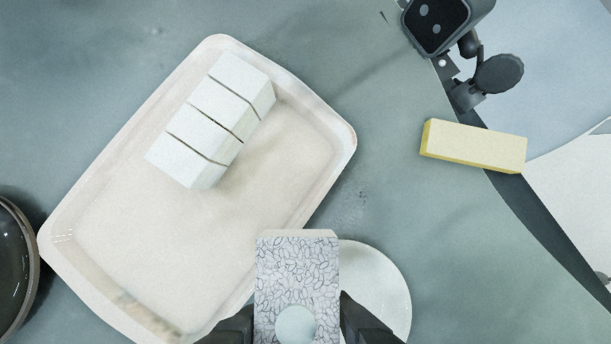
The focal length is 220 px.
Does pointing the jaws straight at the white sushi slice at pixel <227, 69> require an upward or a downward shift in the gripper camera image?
up

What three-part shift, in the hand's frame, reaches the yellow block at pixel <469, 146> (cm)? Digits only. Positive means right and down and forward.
[+13.2, -7.5, +7.3]

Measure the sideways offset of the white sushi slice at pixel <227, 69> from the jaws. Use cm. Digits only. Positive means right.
-4.8

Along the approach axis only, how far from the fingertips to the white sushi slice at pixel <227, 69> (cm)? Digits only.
5.7

